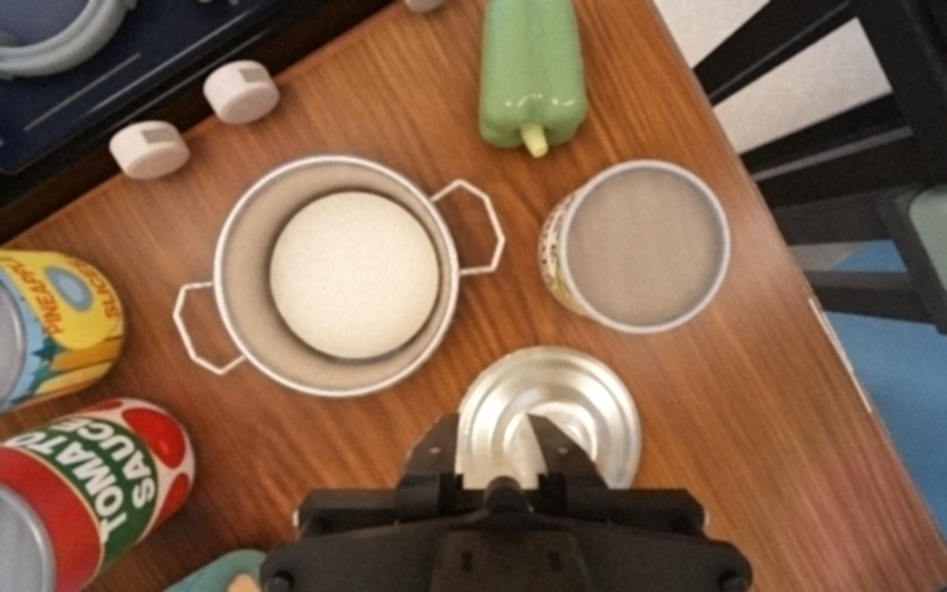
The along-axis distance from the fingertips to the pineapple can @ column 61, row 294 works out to 3 cm.
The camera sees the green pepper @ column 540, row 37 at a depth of 19 cm.
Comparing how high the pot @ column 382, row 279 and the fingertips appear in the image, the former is higher.
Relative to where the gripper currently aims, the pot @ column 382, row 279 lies 5 cm to the left and 6 cm up.
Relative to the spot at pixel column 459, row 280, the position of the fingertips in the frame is lower.
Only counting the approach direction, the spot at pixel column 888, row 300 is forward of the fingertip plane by 19 cm.
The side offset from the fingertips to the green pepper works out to 2 cm to the right.
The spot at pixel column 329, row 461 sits 11 cm from the gripper's fingertips.
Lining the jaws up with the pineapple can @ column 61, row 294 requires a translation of 18 cm to the left and 5 cm up.
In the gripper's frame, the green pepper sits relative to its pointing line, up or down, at 15 cm up.
